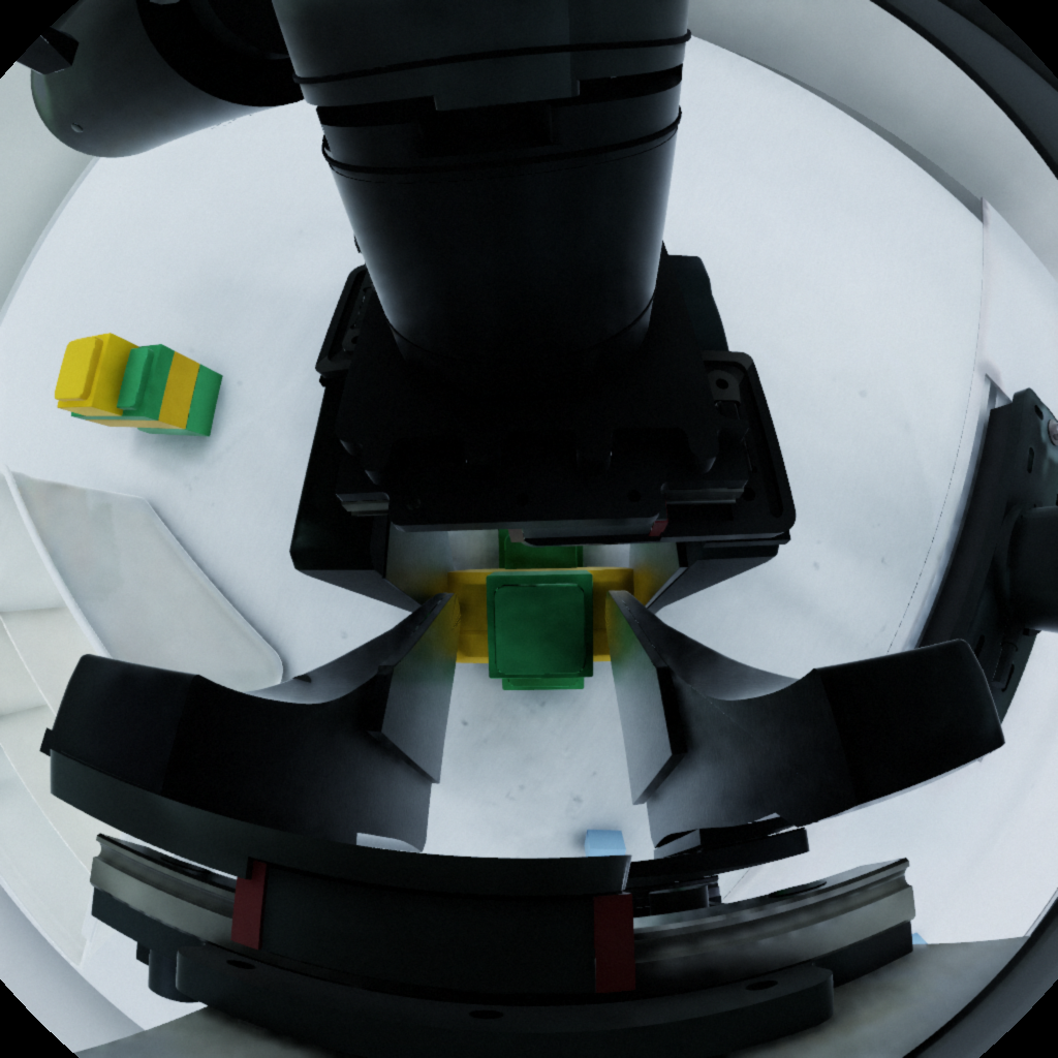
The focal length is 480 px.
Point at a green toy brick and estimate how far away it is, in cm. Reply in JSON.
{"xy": [551, 629], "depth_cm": 13.7}
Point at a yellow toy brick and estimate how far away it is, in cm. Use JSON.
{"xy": [100, 358], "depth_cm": 13.1}
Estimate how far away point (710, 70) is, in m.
0.19
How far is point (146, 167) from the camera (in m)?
0.21
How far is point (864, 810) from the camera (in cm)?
18.1
